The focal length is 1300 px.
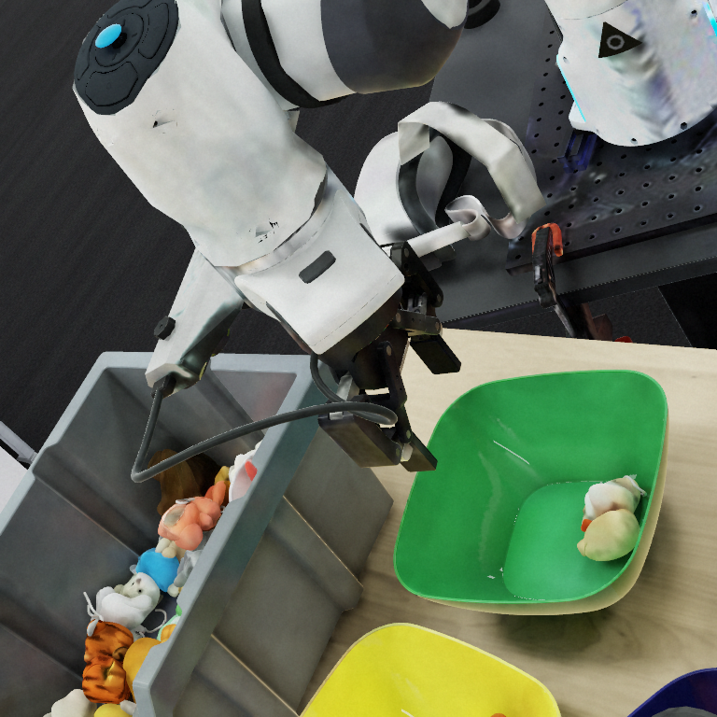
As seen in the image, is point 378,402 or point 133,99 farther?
point 378,402

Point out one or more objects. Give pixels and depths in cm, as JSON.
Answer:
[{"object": "headset", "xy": [410, 201], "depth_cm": 127.1}, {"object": "plush animal", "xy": [612, 498], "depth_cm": 93.4}, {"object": "coral plush toy", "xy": [182, 518], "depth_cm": 110.8}, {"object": "plush tiger", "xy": [105, 680], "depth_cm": 105.9}]

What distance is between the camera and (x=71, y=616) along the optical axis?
1.121 m

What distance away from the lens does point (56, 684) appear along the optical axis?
3.636 feet

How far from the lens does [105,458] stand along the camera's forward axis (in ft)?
3.775

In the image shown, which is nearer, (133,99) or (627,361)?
(133,99)

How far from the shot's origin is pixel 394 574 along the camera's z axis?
1.054m

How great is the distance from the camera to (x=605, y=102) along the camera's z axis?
3.933 feet

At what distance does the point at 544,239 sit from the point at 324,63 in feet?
1.830

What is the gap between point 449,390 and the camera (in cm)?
115.9

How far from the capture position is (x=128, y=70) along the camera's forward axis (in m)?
0.634

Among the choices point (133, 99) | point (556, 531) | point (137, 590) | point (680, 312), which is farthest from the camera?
point (680, 312)

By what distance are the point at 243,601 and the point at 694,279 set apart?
1.853 ft

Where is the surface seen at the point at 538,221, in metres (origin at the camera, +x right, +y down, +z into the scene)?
(0.176, -0.134, 1.265)

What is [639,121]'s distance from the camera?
1.190 m

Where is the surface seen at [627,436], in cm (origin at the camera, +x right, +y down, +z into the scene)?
(20.3, 5.9, 97.6)

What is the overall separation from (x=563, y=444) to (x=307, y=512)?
207 millimetres

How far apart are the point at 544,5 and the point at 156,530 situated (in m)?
0.784
